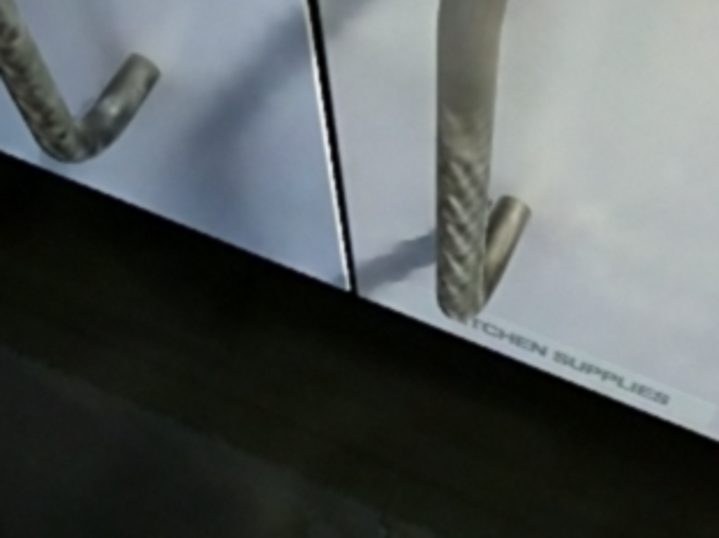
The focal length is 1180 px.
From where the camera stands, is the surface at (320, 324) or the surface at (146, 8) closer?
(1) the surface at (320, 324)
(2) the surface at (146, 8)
(2)
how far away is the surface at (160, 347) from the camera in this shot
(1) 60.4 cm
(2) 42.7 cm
(2)
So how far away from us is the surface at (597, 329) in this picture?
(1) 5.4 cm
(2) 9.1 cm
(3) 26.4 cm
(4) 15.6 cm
(3)
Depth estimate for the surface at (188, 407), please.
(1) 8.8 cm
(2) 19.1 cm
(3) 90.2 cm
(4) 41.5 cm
(4)
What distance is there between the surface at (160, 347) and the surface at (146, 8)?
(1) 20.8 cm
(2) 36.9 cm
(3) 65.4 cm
(1)
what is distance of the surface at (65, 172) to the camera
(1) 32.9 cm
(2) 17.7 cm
(1)
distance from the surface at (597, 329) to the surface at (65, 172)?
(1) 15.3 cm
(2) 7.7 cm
(1)
